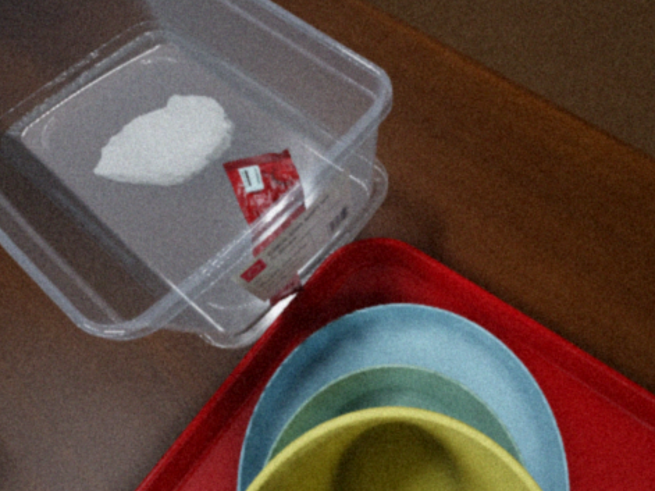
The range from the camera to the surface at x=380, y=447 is 5.3 inches.
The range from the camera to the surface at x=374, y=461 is 5.3 inches.
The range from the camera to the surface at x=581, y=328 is 7.8 inches.
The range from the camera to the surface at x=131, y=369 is 10.3 inches.
